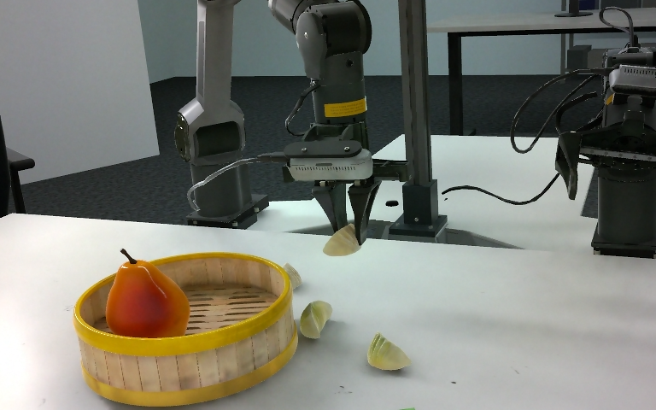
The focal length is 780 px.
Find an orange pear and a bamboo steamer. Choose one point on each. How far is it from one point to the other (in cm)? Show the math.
Orange pear: at (154, 301), depth ≈ 73.0 cm
Bamboo steamer: at (249, 338), depth ≈ 72.2 cm
Offset in the image plane ≈ 9.6 cm
Depth offset = 73.0 - 72.2 = 0.8 cm
Distance = sqrt(offset in the image plane^2 + depth offset^2) = sqrt(9.6^2 + 0.8^2) = 9.6 cm
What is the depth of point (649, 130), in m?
0.85
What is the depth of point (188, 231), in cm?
118.1
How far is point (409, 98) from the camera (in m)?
1.12
